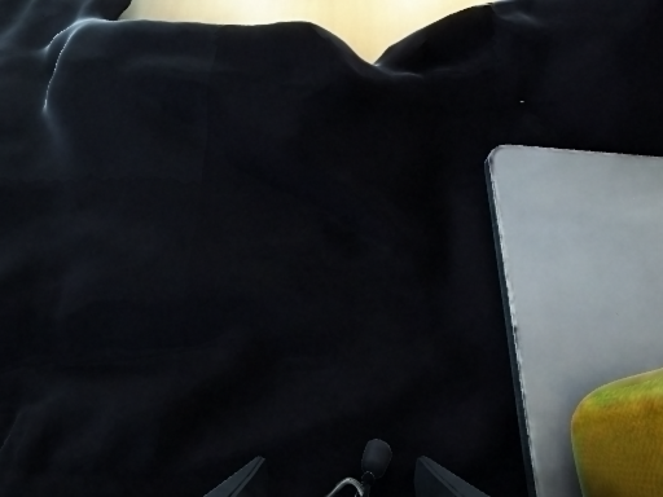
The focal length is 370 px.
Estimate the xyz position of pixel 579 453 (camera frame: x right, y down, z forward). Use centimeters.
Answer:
(6.8, 5.7, 10.3)

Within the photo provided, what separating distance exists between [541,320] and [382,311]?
0.182 ft

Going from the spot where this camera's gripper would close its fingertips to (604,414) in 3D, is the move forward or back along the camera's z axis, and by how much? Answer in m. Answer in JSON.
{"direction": "back", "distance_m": 0.017}

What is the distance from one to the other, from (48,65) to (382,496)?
251mm

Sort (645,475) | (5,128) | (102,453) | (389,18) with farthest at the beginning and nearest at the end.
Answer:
(389,18) → (5,128) → (102,453) → (645,475)

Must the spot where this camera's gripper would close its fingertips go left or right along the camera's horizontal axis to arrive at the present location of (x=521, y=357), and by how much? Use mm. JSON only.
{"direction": "right", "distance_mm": 60}

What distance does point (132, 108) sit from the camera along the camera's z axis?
15.7cm

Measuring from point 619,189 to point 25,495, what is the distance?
0.238m

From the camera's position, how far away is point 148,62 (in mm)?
160

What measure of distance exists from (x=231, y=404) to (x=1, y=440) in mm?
73

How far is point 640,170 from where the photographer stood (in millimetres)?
163

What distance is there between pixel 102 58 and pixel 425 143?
148 mm

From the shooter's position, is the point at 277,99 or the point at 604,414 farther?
the point at 277,99

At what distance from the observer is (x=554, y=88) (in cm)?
17.4

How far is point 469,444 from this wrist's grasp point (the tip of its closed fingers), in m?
0.043

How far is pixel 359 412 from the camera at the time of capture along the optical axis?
0.129m

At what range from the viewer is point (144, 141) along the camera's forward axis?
0.502ft

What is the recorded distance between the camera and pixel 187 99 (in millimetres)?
156

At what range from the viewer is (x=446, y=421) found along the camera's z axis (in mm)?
131

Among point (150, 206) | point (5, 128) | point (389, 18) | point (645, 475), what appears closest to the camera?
point (645, 475)

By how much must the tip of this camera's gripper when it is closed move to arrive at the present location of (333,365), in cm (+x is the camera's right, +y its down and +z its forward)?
(-0.2, -2.4, 2.4)

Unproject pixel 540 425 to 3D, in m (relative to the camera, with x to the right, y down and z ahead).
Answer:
(0.064, 0.054, 0.115)

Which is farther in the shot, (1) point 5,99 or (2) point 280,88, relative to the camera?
(1) point 5,99

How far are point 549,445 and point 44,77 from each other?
10.71 inches

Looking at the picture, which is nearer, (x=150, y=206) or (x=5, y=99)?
(x=150, y=206)

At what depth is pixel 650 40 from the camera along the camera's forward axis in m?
0.161

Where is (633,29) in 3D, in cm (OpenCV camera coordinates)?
(13.0, -9.4, 16.1)
